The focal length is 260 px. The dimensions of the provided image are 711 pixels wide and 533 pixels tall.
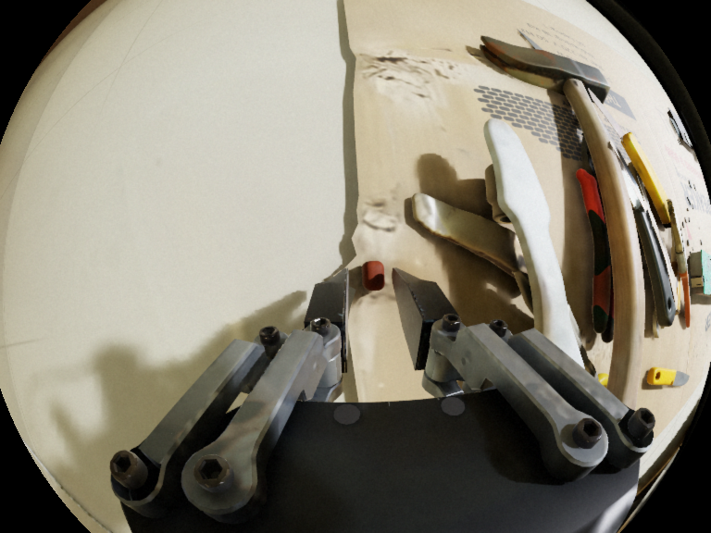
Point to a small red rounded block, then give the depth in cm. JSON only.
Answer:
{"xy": [370, 271], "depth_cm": 13.3}

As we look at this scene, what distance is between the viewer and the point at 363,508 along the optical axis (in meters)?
0.024

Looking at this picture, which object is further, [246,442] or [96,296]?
[96,296]

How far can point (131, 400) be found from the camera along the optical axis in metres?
0.140

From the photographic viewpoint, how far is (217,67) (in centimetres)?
18.0

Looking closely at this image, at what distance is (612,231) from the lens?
12.2 centimetres

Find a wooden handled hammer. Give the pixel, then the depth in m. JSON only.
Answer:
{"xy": [574, 85], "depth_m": 0.146}

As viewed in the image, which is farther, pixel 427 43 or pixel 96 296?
pixel 427 43

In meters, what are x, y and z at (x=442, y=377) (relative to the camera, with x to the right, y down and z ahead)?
(0.025, 0.031, 0.066)

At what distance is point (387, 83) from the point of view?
165 mm

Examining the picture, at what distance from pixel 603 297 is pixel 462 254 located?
0.408 feet

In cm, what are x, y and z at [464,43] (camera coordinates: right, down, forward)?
(11.0, -22.7, 17.7)

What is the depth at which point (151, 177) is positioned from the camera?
0.538 ft

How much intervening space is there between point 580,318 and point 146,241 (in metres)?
0.344

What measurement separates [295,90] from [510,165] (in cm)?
17.0

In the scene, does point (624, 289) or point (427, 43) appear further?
point (427, 43)

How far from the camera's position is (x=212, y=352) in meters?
0.148

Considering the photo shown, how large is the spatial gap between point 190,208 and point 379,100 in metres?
0.160

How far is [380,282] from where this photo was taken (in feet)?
0.439
